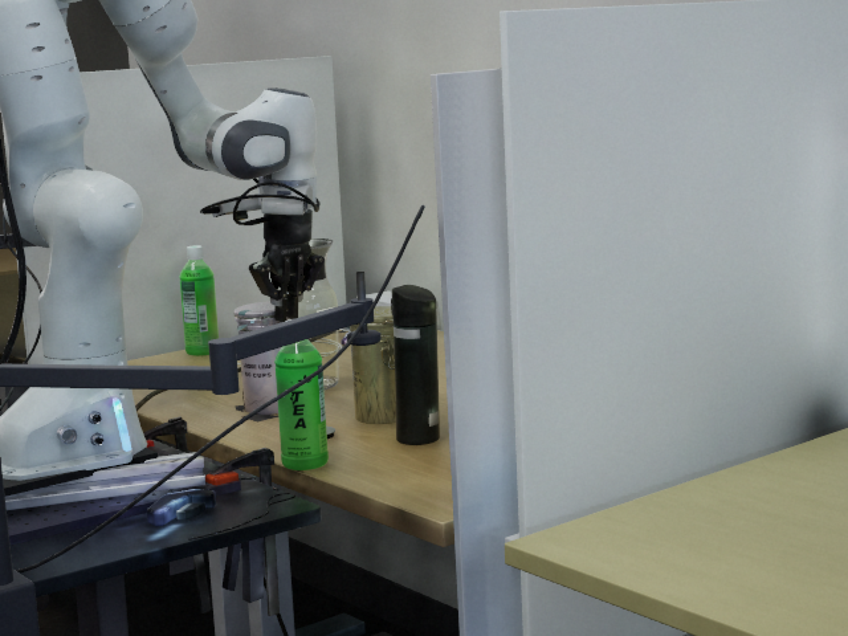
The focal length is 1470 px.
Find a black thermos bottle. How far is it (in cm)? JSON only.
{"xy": [415, 359], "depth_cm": 211.7}
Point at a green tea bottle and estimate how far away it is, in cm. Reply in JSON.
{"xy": [200, 292], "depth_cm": 279.1}
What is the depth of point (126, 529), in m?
1.863
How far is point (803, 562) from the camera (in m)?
1.621
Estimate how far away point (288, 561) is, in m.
3.001
